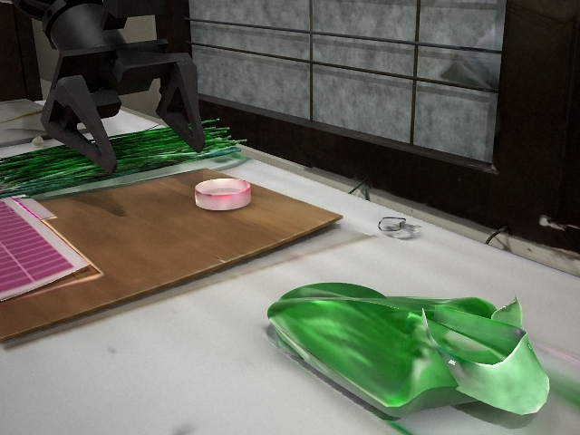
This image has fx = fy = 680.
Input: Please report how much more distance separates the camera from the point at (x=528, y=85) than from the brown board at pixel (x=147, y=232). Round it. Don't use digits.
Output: Twenty inches
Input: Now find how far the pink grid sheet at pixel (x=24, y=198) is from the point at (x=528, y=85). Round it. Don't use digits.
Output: Thirty-two inches
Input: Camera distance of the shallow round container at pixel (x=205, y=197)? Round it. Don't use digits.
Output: Twenty-four inches
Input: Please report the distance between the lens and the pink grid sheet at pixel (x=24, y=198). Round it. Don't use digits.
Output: Twenty-six inches
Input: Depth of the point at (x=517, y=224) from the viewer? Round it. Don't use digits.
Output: Forty-six inches
